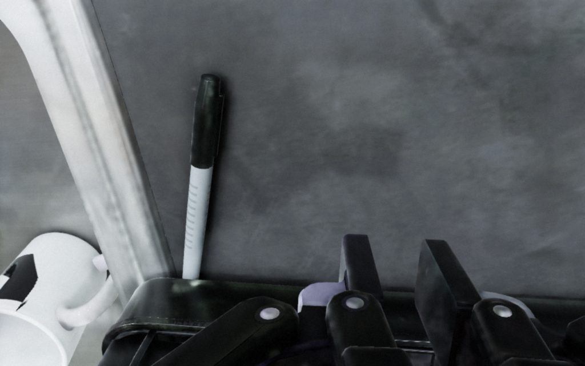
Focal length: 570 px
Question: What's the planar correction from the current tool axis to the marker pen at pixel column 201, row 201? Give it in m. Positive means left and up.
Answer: +0.080, -0.033

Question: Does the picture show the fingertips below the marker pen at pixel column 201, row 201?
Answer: yes

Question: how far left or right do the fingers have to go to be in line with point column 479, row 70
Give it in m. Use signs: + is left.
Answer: -0.058

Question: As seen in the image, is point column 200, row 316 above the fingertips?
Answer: no

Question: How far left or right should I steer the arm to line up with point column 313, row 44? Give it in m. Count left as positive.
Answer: +0.021

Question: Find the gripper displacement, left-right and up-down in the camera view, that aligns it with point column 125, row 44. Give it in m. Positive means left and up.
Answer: +0.112, +0.051

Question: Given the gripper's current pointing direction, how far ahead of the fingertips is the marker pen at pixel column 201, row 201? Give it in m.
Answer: 0.138

